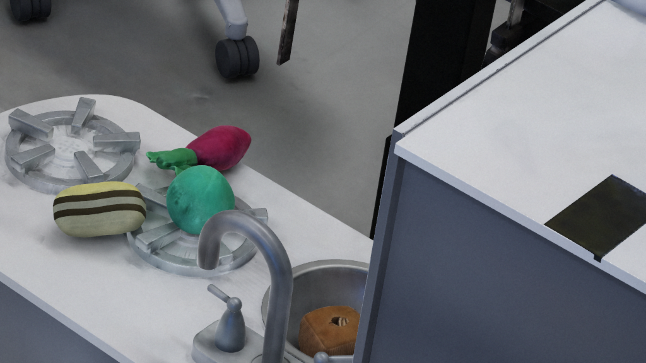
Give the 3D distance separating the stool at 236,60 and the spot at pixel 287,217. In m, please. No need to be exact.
1.0
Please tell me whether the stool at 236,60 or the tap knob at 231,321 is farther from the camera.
stool
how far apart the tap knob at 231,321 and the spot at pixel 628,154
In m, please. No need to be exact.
0.5
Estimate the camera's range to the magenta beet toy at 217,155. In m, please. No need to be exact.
1.9
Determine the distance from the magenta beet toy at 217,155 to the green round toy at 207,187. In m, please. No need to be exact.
0.1
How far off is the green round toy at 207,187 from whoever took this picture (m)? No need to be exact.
1.8
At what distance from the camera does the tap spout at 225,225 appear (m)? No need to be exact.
1.6
